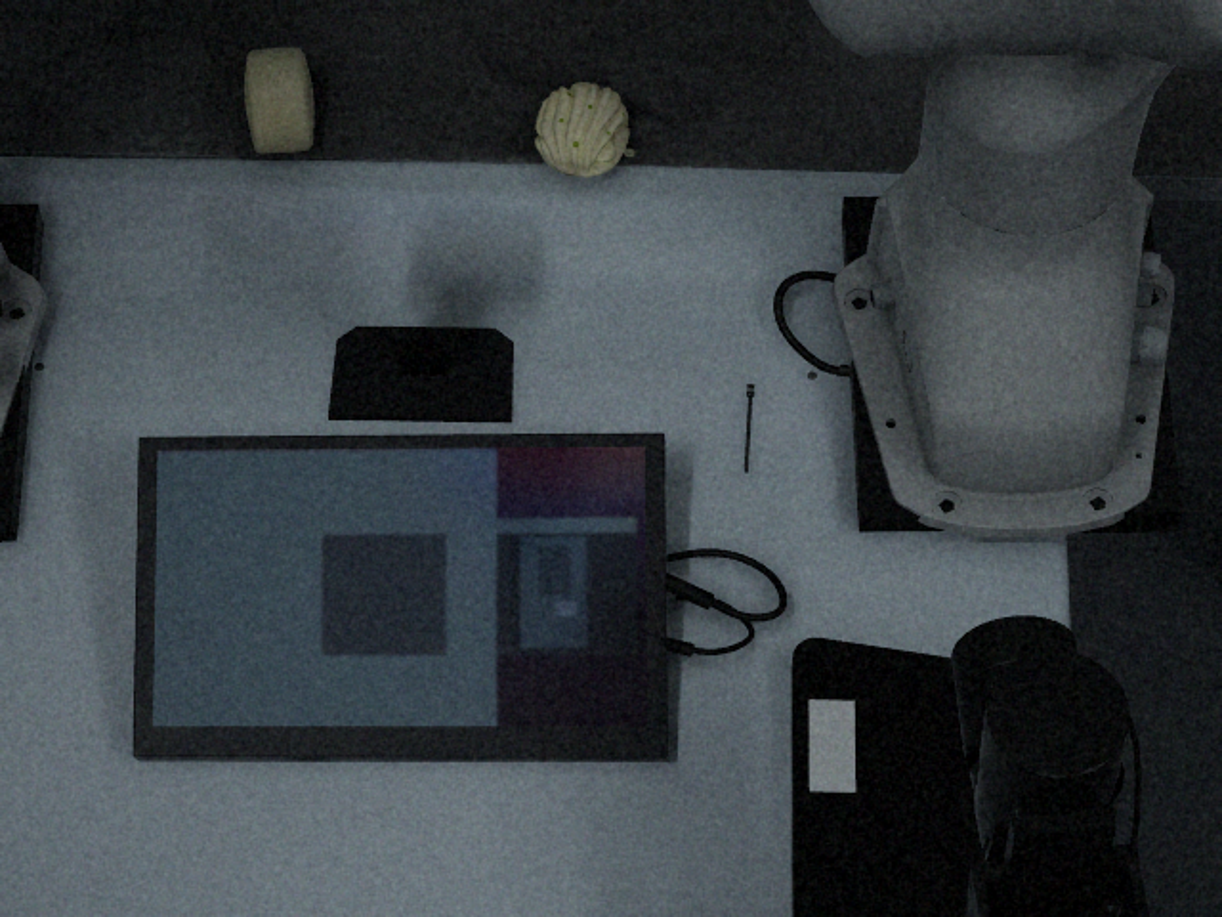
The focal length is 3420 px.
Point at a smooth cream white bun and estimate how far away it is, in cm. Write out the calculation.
Pixel: (272, 67)
Edge pixels: (276, 47), (282, 152)
Size in the image = sqrt((282 - 276)^2 + (152 - 47)^2) = 105 px
Actual size ≈ 6.0 cm
Depth = focal length * actual size / size in the image = 3420 * 6.0 / 105 = 195.4 cm
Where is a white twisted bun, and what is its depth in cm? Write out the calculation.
Pixel: (594, 140)
Edge pixels: (574, 84), (589, 177)
Size in the image = sqrt((589 - 574)^2 + (177 - 84)^2) = 94 px
Actual size ≈ 5.5 cm
Depth = focal length * actual size / size in the image = 3420 * 5.5 / 94 = 200.1 cm
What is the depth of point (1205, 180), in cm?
194.5
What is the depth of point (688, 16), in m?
2.004
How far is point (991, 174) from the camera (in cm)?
169.8
